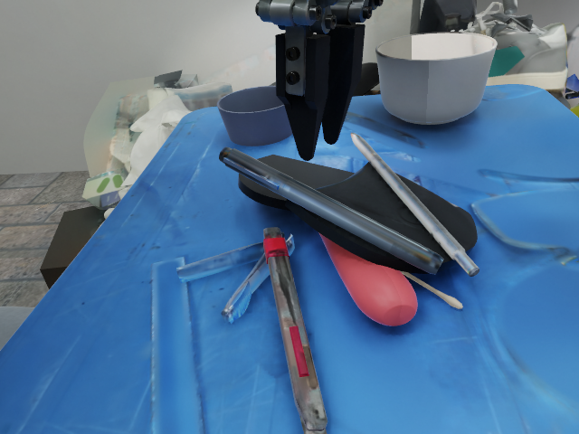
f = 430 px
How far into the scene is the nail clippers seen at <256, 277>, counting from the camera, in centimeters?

Approx. 25.0 cm

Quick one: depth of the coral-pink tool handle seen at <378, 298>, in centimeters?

Approx. 20.5 cm

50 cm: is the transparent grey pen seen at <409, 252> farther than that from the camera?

No

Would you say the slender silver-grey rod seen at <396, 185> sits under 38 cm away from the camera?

Yes

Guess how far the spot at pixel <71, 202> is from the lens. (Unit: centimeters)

Approx. 138.1 cm

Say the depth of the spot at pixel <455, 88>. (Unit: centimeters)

Approx. 38.3 cm

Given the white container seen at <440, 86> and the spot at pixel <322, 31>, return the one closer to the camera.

The spot at pixel <322, 31>

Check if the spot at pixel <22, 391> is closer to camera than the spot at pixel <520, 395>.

No

